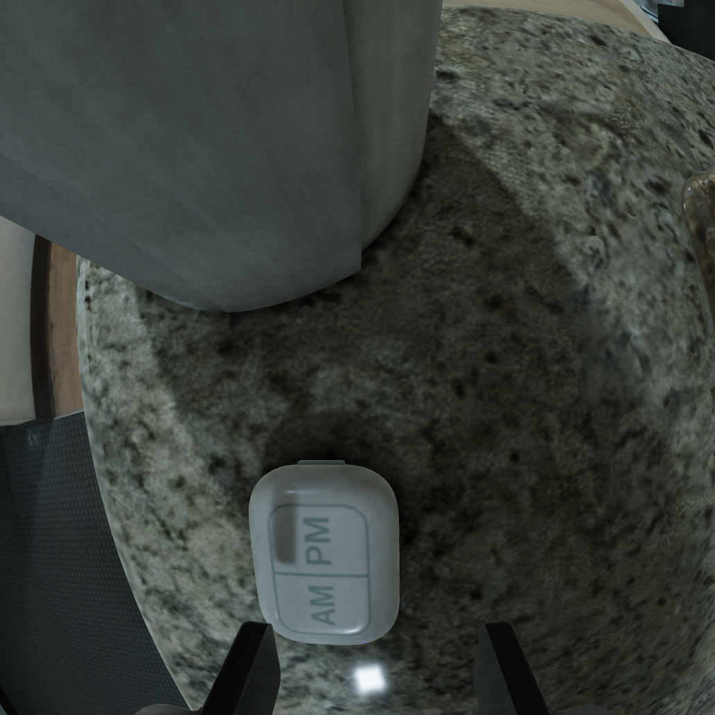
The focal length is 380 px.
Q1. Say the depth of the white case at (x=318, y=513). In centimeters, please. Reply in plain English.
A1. The camera is 9.3 cm from the white case at (x=318, y=513).

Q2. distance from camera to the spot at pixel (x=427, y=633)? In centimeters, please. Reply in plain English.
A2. About 10.7 cm from the camera.

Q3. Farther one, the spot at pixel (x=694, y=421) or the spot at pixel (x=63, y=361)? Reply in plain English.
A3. Farther: the spot at pixel (x=63, y=361)

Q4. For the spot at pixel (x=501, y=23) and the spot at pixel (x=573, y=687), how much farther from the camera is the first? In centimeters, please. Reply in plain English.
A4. It's 3.7 cm deeper.

